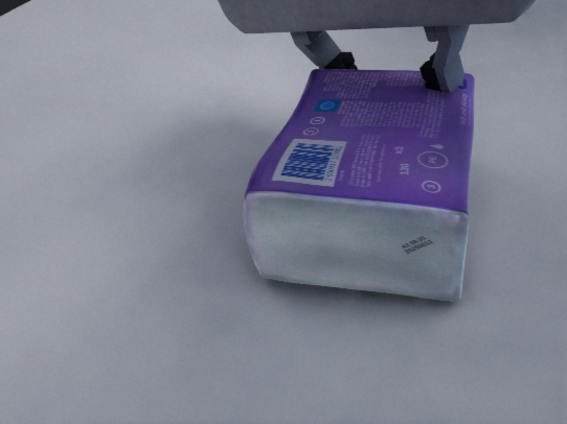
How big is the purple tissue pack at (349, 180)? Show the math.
Physical size: about 10.3 cm
Opposite edges: (251, 175), (468, 187)
Apparent size = sqrt((468 - 251)^2 + (187 - 175)^2) = 217 px
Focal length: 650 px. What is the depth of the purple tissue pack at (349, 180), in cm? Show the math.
Distance from the camera = focal length * physical size / apparent size = 650 * 10.3 / 217 = 30.9 cm
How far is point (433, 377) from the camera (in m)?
0.295
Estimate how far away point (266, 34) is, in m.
0.596
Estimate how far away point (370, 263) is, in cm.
32.3
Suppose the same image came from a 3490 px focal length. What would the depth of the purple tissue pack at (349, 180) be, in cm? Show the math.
Distance from the camera = focal length * physical size / apparent size = 3490 * 10.3 / 217 = 165.7 cm
